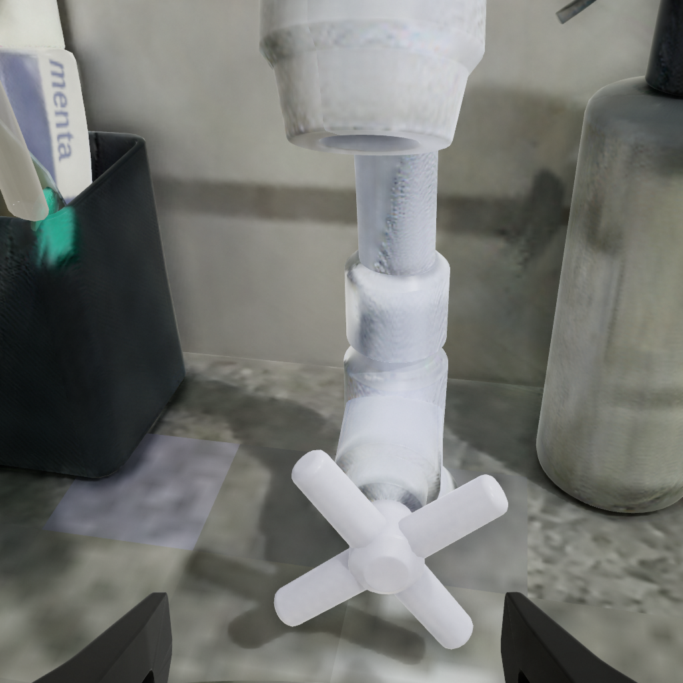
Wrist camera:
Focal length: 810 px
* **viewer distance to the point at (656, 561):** 23.0 cm
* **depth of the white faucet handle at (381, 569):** 17.5 cm
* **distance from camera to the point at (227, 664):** 20.4 cm
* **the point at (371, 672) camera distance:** 20.2 cm
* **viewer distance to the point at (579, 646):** 12.6 cm
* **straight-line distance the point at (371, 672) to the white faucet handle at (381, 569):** 4.3 cm
